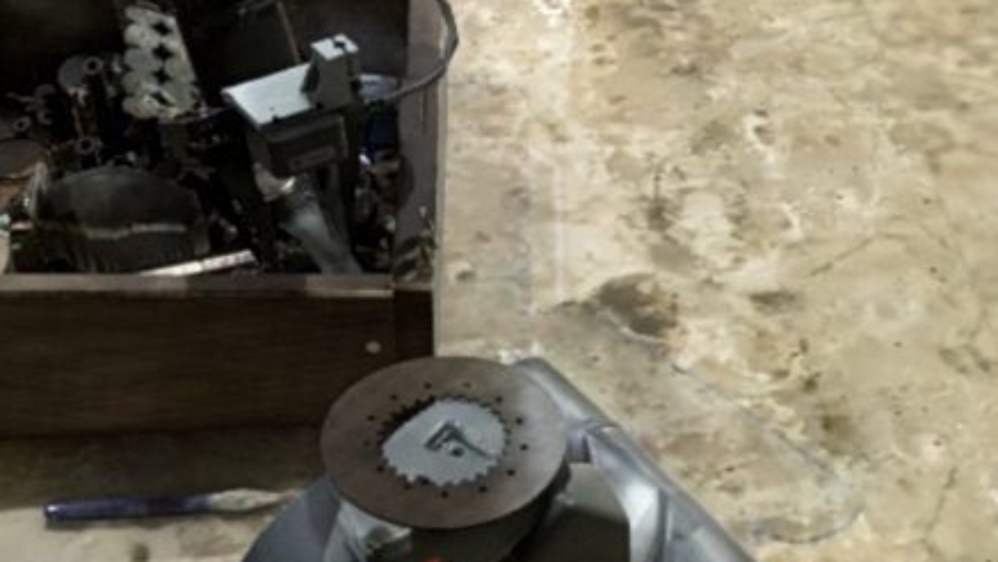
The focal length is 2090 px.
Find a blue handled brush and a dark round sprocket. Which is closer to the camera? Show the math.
Blue handled brush: at (183, 508), depth ~ 112.4 cm
Dark round sprocket: at (377, 391), depth ~ 85.1 cm
Depths: 85.1 < 112.4
Closer: dark round sprocket
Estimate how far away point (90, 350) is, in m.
1.123
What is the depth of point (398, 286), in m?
1.107
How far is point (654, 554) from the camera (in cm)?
103.2
